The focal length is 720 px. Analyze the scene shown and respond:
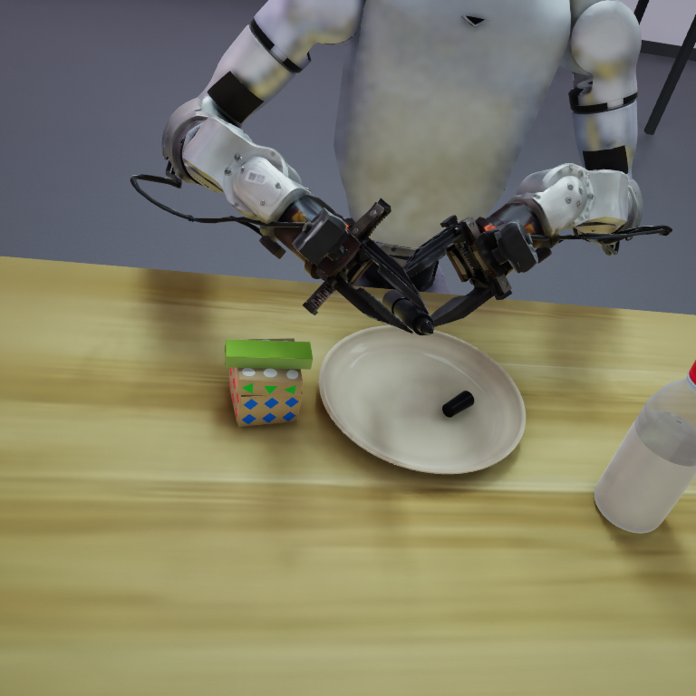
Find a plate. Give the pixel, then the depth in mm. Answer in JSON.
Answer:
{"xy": [408, 388], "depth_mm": 693}

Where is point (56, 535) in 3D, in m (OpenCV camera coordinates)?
(-0.210, 0.135, 0.516)

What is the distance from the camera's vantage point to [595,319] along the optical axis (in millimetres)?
848

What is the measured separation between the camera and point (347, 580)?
1.728ft

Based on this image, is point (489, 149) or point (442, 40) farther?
point (489, 149)

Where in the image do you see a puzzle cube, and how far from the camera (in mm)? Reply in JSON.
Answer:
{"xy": [261, 401], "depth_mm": 610}

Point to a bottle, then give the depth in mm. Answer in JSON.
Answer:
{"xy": [665, 468], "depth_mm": 552}

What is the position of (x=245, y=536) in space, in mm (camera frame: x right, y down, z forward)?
(-78, 143, 541)

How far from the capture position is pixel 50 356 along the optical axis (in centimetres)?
65.2

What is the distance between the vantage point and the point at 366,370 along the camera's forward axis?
0.704 metres

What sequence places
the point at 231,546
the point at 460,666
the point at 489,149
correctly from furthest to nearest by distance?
the point at 489,149, the point at 231,546, the point at 460,666

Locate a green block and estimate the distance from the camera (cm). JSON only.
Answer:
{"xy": [239, 351], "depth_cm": 59.9}

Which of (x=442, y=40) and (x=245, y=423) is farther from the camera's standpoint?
(x=442, y=40)

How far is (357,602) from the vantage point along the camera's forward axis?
1.688ft

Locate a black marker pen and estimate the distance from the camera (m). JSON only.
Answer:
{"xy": [408, 309], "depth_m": 0.559}

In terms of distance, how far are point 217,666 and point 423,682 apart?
0.447 feet

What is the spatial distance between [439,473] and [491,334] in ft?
0.798

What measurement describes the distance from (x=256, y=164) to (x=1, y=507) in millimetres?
327

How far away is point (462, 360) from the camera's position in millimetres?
731

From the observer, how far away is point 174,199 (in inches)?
95.37

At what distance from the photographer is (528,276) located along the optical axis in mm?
2419

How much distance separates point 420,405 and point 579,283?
1926 millimetres
